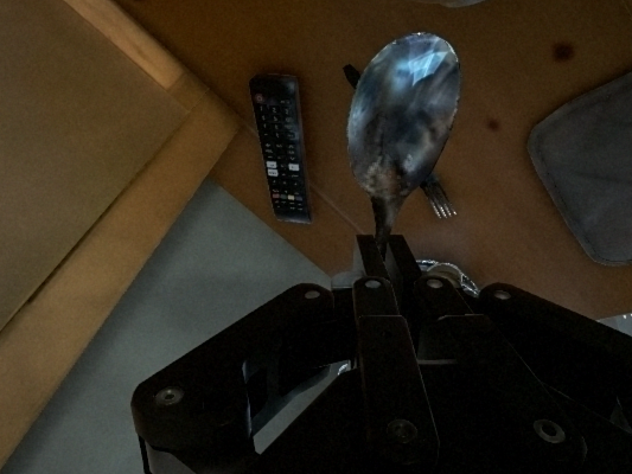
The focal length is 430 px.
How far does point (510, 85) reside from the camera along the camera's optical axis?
356 millimetres

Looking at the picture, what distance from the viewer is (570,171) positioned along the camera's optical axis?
1.268 ft

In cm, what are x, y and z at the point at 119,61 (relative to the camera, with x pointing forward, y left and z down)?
(37.1, 16.8, -15.0)

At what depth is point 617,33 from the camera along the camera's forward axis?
31.0 centimetres

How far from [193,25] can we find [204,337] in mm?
297

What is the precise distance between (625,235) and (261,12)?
40.1 centimetres

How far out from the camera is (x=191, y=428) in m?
0.080

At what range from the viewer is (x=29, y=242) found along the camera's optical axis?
28.2cm

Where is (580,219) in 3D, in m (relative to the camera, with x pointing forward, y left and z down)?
(0.421, -0.261, -0.017)

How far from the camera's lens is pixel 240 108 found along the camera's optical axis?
1.451 ft

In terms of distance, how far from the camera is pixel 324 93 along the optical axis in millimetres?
405

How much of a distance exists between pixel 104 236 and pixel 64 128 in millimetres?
86

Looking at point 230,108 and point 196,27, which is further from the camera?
point 230,108

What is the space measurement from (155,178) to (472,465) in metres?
0.340

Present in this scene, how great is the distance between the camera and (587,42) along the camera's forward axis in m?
0.319

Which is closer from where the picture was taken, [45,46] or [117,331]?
[45,46]

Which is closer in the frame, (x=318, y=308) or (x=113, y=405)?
(x=318, y=308)
